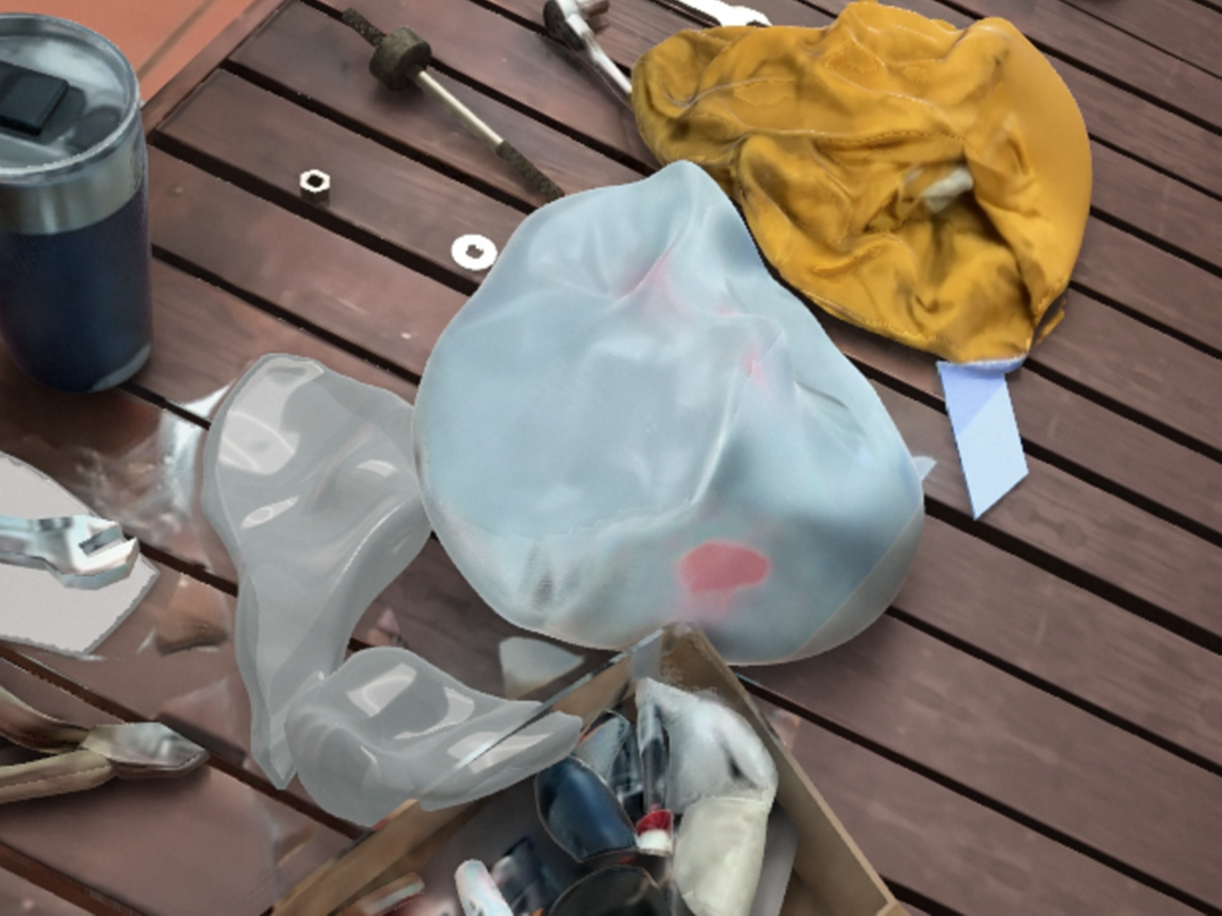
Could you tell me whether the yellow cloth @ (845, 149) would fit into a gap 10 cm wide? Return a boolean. false
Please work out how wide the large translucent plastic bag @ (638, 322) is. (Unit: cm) The estimated width of the large translucent plastic bag @ (638, 322) is 20.4 cm.
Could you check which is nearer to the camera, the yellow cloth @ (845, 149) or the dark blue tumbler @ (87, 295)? Looking at the yellow cloth @ (845, 149) and the dark blue tumbler @ (87, 295), what sits nearer the lens is the dark blue tumbler.
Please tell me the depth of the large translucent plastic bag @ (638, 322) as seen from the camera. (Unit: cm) The large translucent plastic bag @ (638, 322) lies at roughly 53.1 cm from the camera.
